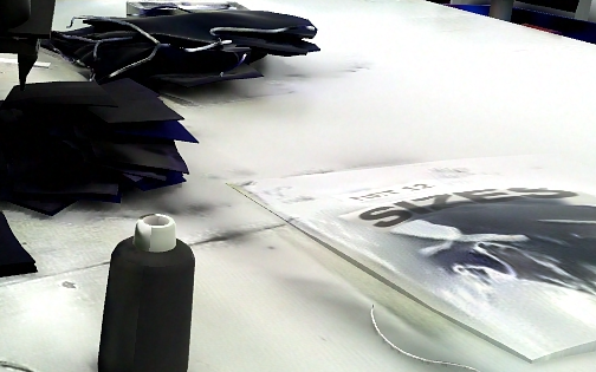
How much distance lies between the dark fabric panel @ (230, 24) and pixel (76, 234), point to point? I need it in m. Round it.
Approx. 0.68 meters.

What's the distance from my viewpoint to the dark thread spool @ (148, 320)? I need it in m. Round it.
Approx. 0.61 meters.

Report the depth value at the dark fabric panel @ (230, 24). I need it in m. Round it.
Approx. 1.47 meters.

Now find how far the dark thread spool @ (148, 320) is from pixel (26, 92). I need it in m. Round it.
Approx. 0.53 meters.

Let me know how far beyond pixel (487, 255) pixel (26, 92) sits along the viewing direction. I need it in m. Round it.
Approx. 0.24 meters.

